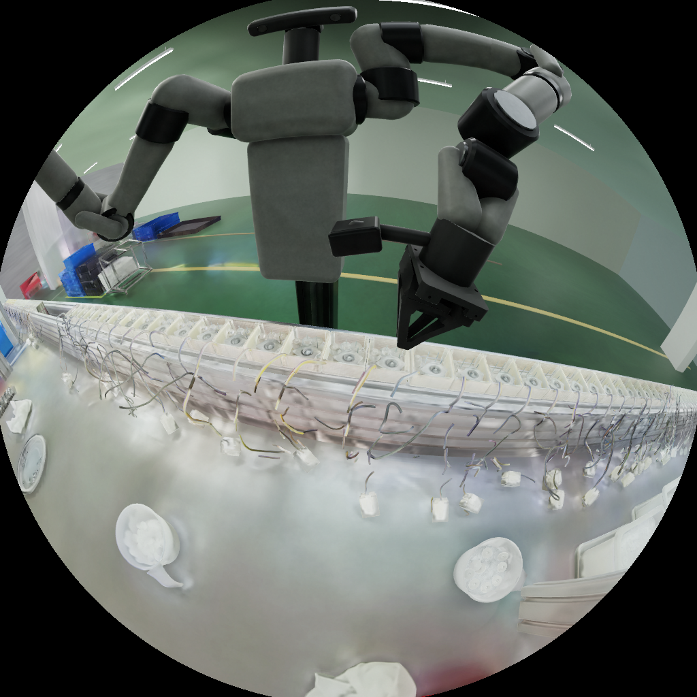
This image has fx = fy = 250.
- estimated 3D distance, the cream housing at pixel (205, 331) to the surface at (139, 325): 16.9 centimetres
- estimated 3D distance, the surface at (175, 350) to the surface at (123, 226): 29.6 centimetres
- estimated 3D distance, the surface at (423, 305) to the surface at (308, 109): 31.8 centimetres
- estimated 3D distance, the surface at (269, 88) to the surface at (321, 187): 19.2 centimetres
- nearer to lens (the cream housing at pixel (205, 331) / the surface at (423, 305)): the surface at (423, 305)
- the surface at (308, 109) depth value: 22.2 centimetres
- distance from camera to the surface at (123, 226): 29.0 centimetres
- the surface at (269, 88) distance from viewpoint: 19.5 centimetres
